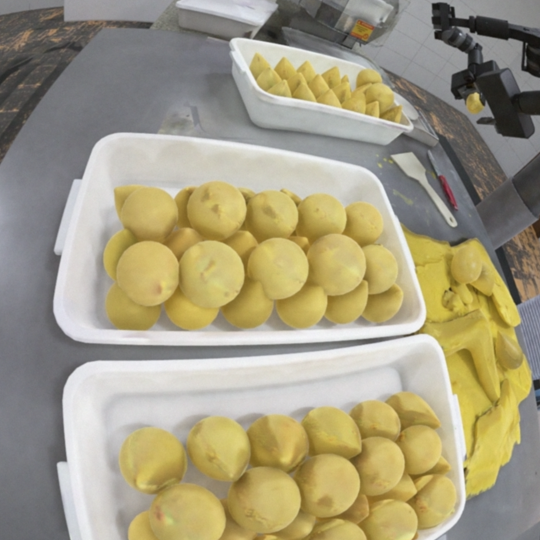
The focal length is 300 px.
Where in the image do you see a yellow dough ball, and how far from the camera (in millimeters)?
(467, 262), 422 millimeters

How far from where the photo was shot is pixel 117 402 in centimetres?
25.9

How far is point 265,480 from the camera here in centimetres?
19.3

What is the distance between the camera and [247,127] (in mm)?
514

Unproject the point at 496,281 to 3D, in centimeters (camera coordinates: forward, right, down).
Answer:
(54.3, 50.4, 2.5)

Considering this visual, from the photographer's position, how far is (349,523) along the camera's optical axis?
7.65 inches

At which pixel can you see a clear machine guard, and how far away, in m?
(334, 1), 0.618 m

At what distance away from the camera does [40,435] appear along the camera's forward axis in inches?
8.43

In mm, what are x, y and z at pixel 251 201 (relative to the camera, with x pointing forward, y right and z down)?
(314, -19, -72)

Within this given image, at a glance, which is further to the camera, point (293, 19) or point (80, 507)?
point (293, 19)

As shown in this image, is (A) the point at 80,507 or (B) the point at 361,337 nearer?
(A) the point at 80,507

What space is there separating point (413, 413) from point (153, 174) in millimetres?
449

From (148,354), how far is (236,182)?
264 millimetres

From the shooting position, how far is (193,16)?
0.644 m

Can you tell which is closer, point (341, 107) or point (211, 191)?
point (211, 191)

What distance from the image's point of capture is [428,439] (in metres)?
0.249

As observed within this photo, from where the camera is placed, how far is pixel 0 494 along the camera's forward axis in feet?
0.529

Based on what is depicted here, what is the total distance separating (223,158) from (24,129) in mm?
373

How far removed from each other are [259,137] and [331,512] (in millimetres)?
548
